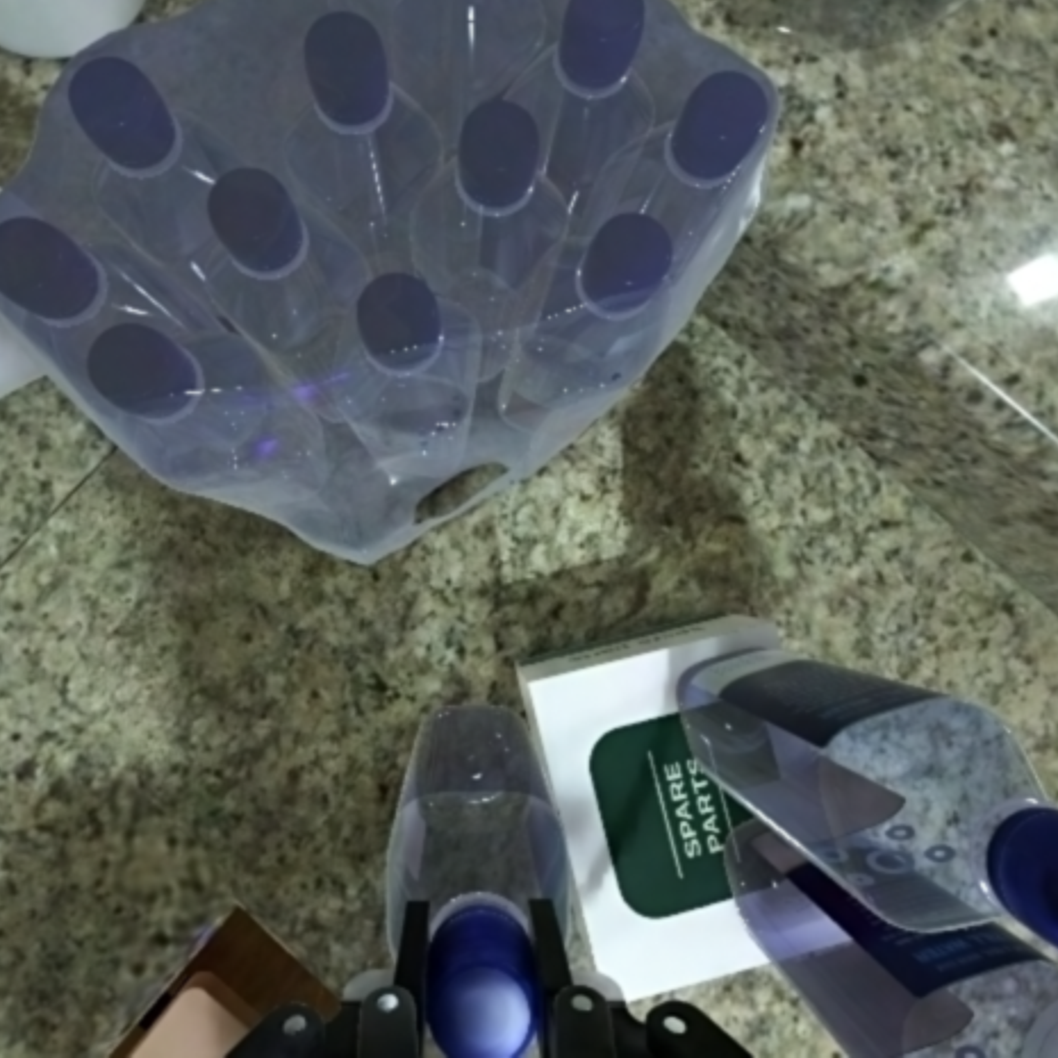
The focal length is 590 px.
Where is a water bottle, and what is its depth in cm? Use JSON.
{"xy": [868, 770], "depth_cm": 17.3}
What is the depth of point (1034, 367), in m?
0.274
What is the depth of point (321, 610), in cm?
37.0
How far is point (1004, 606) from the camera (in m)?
0.382
